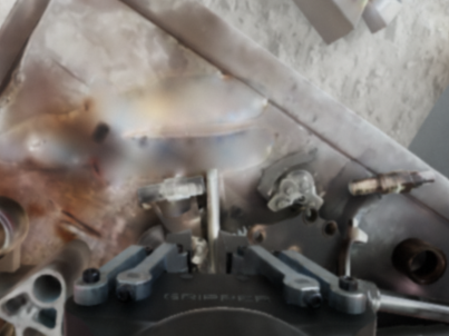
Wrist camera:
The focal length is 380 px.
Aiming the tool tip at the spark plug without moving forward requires 134mm to the right and 25mm up.
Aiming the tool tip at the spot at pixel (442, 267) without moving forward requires 172mm to the right and 36mm down.
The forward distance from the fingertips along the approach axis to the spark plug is 41mm.
